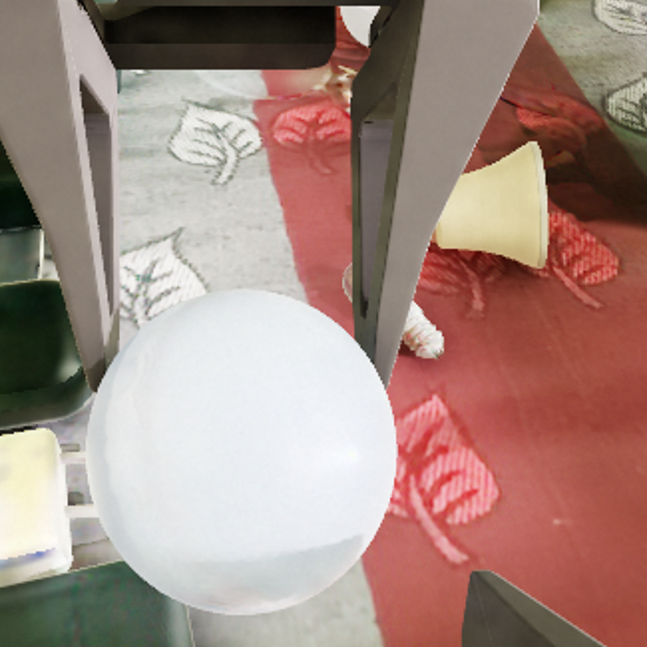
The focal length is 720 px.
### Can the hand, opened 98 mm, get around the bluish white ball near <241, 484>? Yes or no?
yes

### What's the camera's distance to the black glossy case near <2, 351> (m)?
0.262 m

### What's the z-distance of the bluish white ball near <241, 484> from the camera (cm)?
11.2 cm

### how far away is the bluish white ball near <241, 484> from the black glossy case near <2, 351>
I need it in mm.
172 mm

